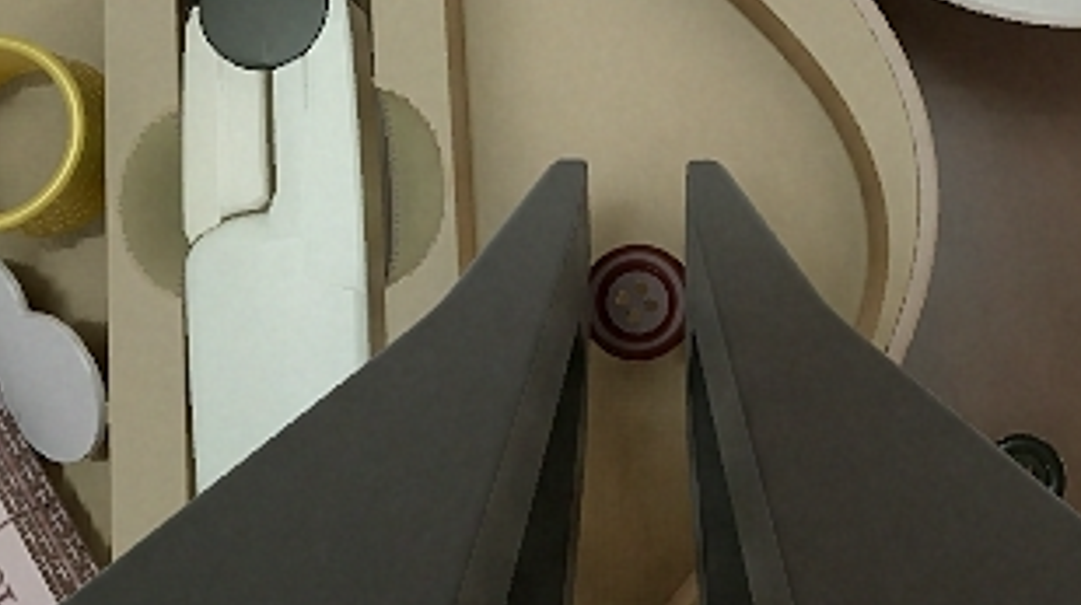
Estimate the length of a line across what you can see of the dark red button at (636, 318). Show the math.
Physical size ≈ 1.1 cm
Endpoints: (636, 244), (636, 362)
Apparent size = 362 - 244 = 118 px
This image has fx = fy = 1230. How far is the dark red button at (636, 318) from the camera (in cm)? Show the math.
Depth = focal length * physical size / apparent size = 1230 * 1.1 / 118 = 11.5 cm
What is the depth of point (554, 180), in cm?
10.4
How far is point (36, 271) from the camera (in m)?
0.13
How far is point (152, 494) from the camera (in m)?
0.12
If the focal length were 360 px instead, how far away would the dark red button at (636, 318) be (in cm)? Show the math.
Depth = focal length * physical size / apparent size = 360 * 1.1 / 118 = 3.4 cm
